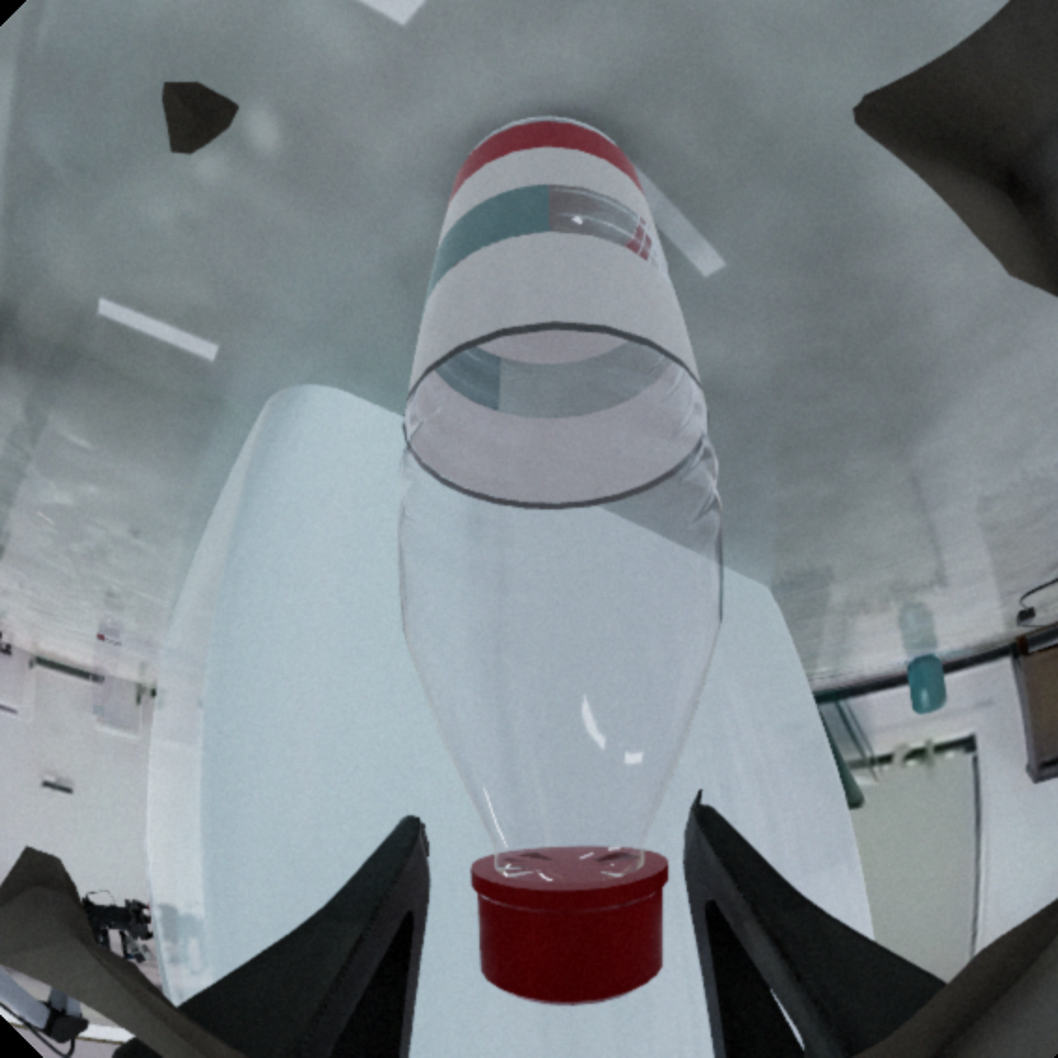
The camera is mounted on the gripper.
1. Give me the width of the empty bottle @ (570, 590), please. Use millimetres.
I'd put it at 51 millimetres.
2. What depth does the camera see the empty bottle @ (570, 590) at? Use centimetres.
I'd say 6.4 centimetres.
